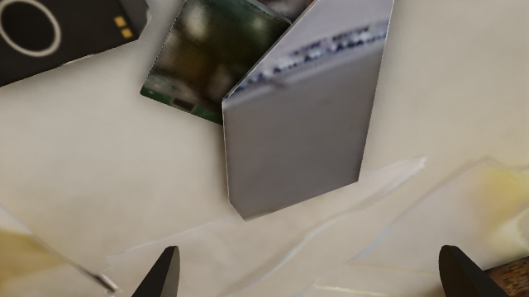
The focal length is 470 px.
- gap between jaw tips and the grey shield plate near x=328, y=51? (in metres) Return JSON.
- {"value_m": 0.043}
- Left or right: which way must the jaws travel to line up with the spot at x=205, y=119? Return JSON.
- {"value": "left"}
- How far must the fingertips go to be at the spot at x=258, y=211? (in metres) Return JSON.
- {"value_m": 0.052}
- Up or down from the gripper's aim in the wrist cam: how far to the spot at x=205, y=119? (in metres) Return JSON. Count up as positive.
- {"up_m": 0.008}
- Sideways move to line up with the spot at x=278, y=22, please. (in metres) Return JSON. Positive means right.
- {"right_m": -0.006}
